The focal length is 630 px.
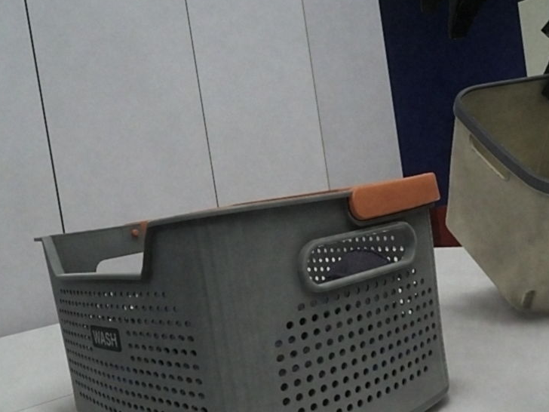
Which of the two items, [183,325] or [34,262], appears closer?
[183,325]

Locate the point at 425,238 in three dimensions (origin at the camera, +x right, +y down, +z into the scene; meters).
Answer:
(0.127, 0.027, 0.525)

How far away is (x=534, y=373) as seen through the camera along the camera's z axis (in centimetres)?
58.2

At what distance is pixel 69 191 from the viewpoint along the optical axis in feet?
4.55

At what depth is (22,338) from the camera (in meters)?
1.22

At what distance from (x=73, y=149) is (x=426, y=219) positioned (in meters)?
1.05

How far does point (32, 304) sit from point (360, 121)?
115.6 centimetres

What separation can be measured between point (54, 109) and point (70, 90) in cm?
5.9

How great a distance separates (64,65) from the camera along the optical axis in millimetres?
1406

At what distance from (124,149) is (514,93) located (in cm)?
91.2

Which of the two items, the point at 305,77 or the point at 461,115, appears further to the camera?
the point at 305,77

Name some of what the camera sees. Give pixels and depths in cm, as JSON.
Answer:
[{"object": "gray basket", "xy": [266, 280], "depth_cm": 41.6}]

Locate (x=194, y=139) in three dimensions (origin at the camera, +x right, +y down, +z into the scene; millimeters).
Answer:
(-201, -166, 1600)

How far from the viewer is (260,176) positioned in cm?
171.7

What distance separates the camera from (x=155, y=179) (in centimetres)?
152.2

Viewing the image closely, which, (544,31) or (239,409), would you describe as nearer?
(239,409)

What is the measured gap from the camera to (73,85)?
1.42 m

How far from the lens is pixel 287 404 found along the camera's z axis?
42.4cm
